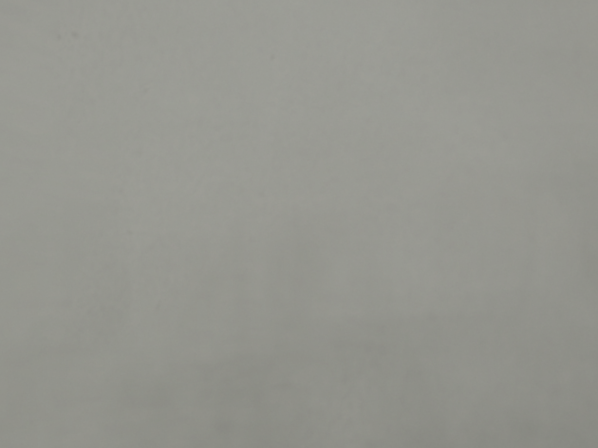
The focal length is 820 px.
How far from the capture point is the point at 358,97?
0.283 meters

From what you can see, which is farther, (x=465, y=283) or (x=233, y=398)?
(x=465, y=283)

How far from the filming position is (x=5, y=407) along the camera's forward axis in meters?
0.219

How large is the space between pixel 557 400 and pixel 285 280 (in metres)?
0.083

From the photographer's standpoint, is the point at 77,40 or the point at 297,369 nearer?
the point at 297,369

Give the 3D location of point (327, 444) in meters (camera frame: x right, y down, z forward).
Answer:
(0.007, 0.058, 0.213)

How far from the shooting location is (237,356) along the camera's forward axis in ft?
0.747

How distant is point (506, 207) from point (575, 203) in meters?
0.022

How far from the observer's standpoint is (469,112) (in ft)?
0.914

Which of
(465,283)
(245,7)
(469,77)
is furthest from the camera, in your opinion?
(245,7)

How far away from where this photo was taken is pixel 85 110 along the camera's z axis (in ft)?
0.917

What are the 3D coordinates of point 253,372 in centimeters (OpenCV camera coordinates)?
(-1.2, 4.1, 22.5)

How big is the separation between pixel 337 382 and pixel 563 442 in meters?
0.061

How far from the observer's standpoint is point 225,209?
256mm

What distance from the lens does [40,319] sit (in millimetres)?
234

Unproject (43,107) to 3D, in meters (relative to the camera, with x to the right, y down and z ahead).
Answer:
(-0.088, -0.040, 0.280)

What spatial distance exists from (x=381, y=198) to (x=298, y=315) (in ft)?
0.161

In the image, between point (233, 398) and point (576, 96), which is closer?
point (233, 398)

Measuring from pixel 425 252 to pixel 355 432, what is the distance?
6.1 cm

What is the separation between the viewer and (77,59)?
293mm

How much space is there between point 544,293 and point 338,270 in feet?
0.199

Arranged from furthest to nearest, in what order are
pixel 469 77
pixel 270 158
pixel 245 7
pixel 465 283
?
pixel 245 7, pixel 469 77, pixel 270 158, pixel 465 283

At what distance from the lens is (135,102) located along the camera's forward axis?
282mm
